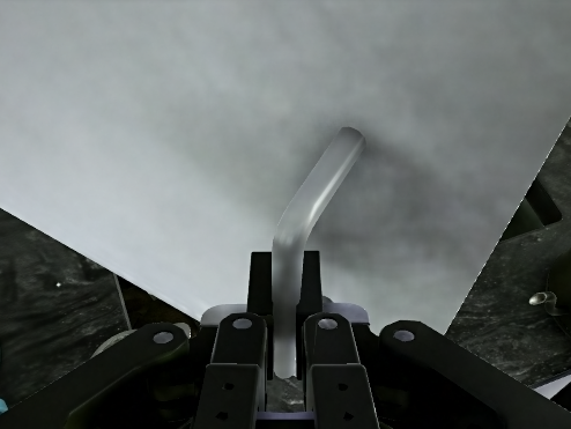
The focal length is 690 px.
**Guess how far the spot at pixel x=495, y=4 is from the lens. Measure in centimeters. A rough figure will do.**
About 12 centimeters.

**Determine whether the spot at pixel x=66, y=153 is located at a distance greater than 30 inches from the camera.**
No.

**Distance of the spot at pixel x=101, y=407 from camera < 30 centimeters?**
Yes.

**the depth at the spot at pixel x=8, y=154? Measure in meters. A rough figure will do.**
About 0.31 meters.

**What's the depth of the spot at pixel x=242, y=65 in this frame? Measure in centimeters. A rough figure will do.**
About 17 centimeters.

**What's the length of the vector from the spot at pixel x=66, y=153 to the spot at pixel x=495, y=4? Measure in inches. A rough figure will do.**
About 8 inches.

